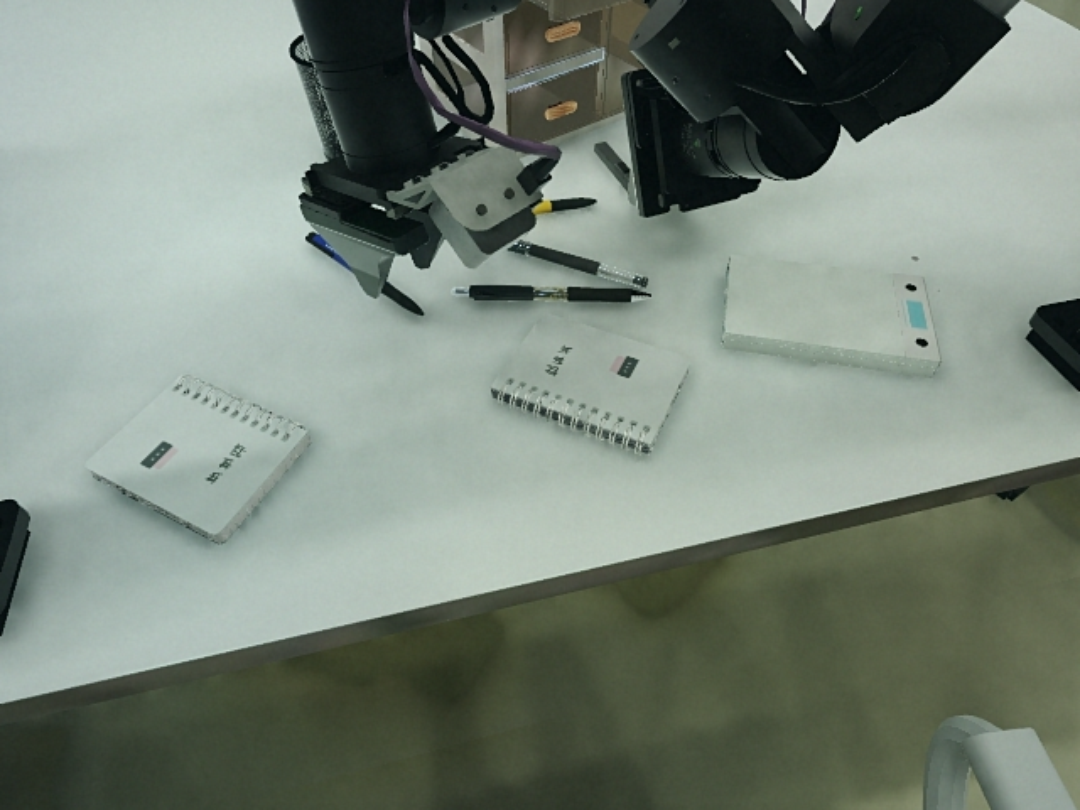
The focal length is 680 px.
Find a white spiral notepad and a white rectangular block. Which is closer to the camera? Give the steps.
White spiral notepad: at (233, 448), depth ≈ 41.6 cm
White rectangular block: at (812, 297), depth ≈ 49.5 cm
Comparison: 41.6 < 49.5
Closer to the camera: white spiral notepad
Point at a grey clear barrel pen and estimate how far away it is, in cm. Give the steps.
Pixel: (584, 262)
Edge pixels: (528, 249), (647, 283)
Span in the image = √((647 - 528)² + (283 - 249)²) = 124 px
True span ≈ 10.1 cm
Distance from the camera = focal length · true span / span in the image = 680 · 10.1 / 124 = 55.4 cm
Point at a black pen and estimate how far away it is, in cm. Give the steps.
Pixel: (507, 294)
Edge pixels: (450, 291), (651, 296)
Span in the image = √((651 - 450)² + (296 - 291)²) = 201 px
True span ≈ 15.1 cm
Distance from the camera = focal length · true span / span in the image = 680 · 15.1 / 201 = 51.1 cm
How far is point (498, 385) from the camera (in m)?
0.45
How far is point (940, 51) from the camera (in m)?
0.33
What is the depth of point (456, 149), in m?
0.40
